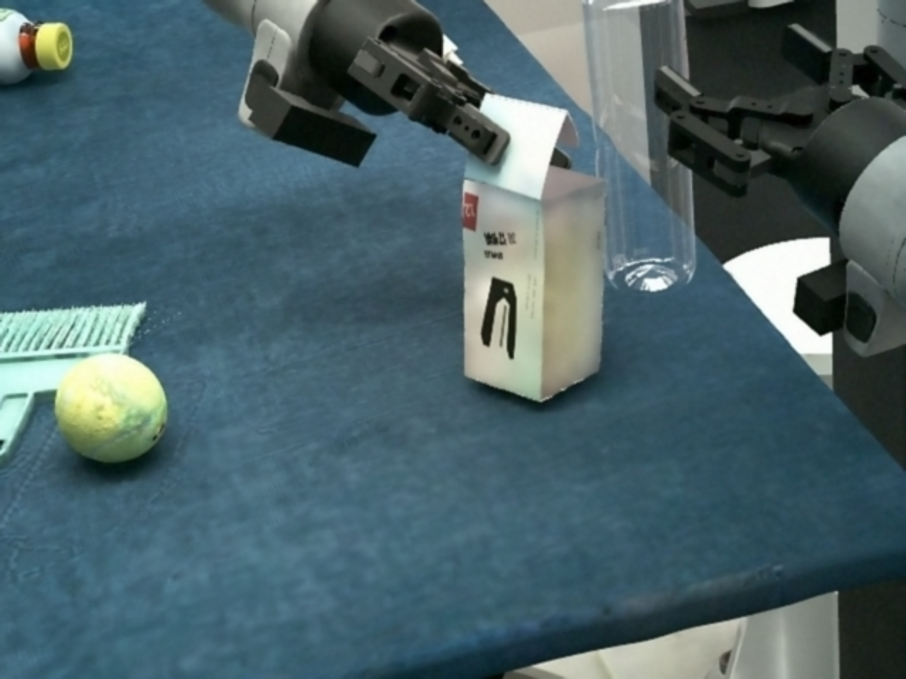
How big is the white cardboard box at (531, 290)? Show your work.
Real span ≈ 17.8 cm
Endpoints: (528, 398), (537, 103)
Span in pixels = √((537 - 528)² + (398 - 103)²) = 295 px
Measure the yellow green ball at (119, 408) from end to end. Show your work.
Real span ≈ 6.5 cm
Endpoints: (55, 408), (166, 408)
Span in pixels = 166 - 55 = 111 px
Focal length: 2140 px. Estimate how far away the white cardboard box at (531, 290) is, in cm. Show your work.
Depth = focal length · real span / span in pixels = 2140 · 17.8 / 295 = 129.1 cm
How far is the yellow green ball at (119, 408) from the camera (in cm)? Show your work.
Depth = focal length · real span / span in pixels = 2140 · 6.5 / 111 = 125.3 cm
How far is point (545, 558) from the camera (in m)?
1.146
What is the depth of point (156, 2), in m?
2.007
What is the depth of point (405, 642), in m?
1.093
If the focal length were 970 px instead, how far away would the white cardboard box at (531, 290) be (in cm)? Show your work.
Depth = focal length · real span / span in pixels = 970 · 17.8 / 295 = 58.5 cm
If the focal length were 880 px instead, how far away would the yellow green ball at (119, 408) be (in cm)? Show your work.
Depth = focal length · real span / span in pixels = 880 · 6.5 / 111 = 51.5 cm
